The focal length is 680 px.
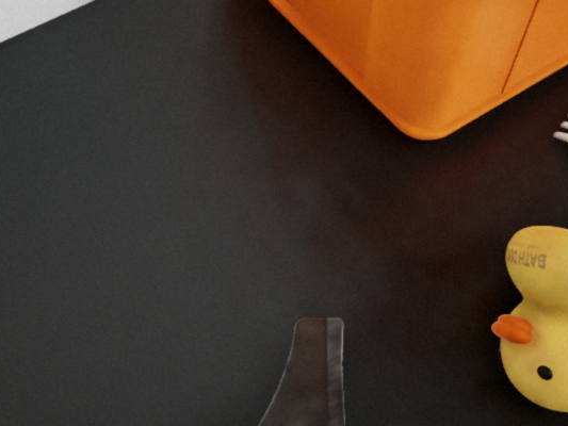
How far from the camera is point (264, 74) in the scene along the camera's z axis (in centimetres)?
23.4

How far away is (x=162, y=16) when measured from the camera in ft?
0.818

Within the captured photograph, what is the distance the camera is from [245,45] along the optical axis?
0.791 ft

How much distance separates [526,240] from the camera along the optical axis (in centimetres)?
16.4

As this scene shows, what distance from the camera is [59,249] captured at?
0.643 feet

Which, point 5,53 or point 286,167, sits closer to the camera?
point 286,167

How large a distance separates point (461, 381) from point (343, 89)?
0.103 m

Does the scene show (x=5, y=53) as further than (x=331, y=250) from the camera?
Yes

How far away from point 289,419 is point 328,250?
0.372 ft

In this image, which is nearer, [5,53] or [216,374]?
[216,374]

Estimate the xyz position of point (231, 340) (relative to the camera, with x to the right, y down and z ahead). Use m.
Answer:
(-0.014, 0.034, 0.181)

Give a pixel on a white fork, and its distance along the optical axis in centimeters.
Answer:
[561,135], 21.5 centimeters

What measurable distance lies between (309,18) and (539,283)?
0.120 meters

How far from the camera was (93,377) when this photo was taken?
0.176 m

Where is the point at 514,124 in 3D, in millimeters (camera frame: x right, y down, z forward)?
(74, -29, 221)

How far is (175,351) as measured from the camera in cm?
17.9

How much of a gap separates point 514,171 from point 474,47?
0.151 ft

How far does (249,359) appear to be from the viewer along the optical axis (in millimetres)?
178
